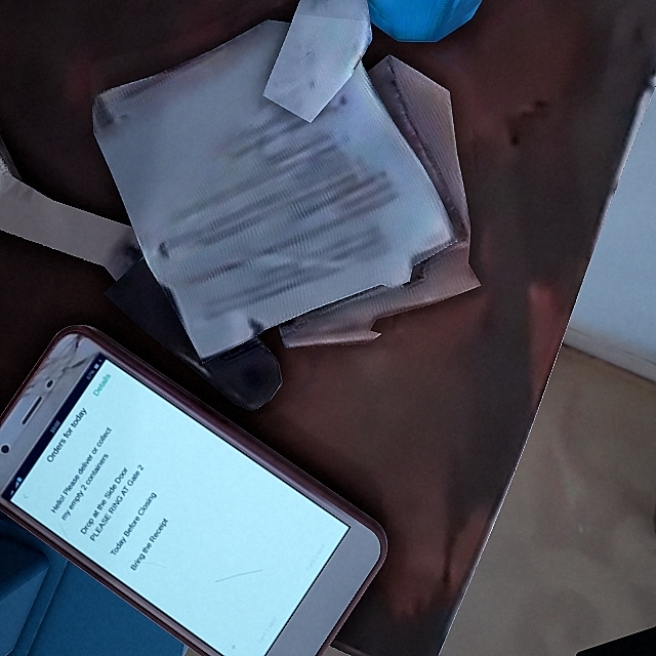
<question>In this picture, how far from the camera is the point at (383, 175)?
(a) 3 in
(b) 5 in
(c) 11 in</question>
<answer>(c) 11 in</answer>
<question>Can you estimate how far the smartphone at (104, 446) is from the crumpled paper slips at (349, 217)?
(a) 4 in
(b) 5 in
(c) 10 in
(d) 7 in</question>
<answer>(b) 5 in</answer>
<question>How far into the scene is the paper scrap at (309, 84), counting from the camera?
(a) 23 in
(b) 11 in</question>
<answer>(b) 11 in</answer>
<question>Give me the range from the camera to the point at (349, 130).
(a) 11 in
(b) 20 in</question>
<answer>(a) 11 in</answer>
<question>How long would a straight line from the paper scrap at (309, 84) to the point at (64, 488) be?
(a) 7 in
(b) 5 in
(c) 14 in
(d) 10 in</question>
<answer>(a) 7 in</answer>
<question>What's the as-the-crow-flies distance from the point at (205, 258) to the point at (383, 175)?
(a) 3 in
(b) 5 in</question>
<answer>(a) 3 in</answer>
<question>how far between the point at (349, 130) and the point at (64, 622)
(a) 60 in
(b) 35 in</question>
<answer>(b) 35 in</answer>
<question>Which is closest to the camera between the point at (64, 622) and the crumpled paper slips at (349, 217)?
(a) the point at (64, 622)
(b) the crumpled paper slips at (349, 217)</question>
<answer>(b) the crumpled paper slips at (349, 217)</answer>
